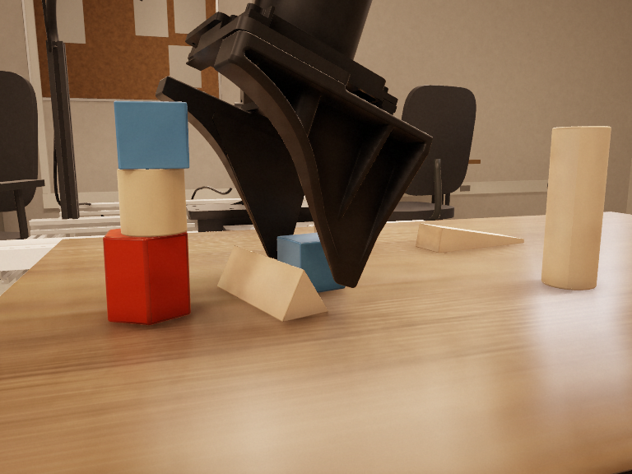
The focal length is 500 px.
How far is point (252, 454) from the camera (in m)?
0.132
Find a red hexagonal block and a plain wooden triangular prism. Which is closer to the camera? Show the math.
Red hexagonal block: pixel (148, 293), depth ≈ 22.7 cm
Plain wooden triangular prism: pixel (261, 291), depth ≈ 25.7 cm
Compare the depths: 22.7 < 25.7
Answer: red hexagonal block
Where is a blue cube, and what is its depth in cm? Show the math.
Location: (153, 133)
Edges: (116, 135), (188, 134)
Apparent size = √((188 - 116)² + (135 - 134)²) = 72 px
True size ≈ 3.0 cm
Depth = focal length · true size / apparent size = 500 · 3.0 / 72 = 20.8 cm
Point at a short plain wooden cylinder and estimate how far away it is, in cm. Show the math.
Location: (164, 211)
Edges: (119, 203), (185, 200)
Apparent size = √((185 - 119)² + (203 - 200)²) = 66 px
True size ≈ 2.9 cm
Depth = focal length · true size / apparent size = 500 · 2.9 / 66 = 22.0 cm
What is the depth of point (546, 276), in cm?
29.5
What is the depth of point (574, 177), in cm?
27.5
